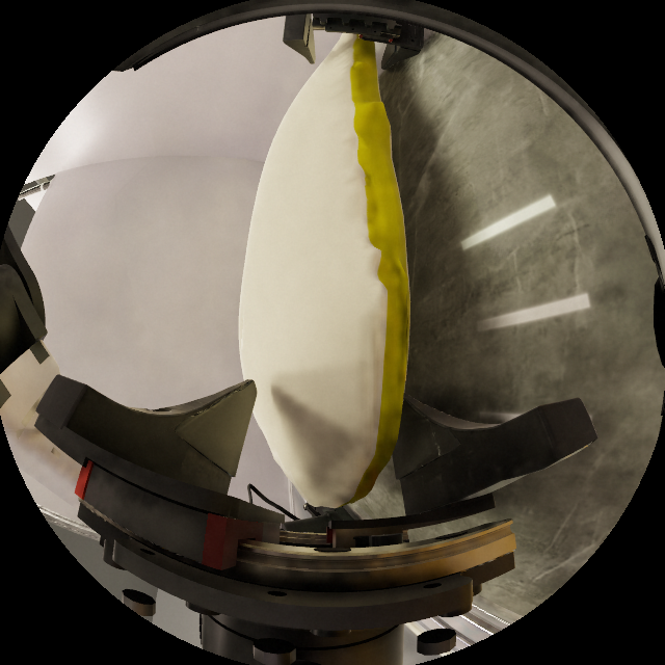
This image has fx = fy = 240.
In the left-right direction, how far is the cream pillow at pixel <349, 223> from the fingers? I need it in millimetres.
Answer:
right: 16 mm
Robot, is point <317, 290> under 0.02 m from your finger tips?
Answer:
no
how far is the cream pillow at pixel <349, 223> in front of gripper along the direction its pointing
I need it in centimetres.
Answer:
2.7 cm
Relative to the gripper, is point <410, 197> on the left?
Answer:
no
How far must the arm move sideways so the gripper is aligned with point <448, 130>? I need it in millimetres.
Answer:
right: 85 mm
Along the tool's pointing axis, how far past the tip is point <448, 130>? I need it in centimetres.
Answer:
8.8 cm
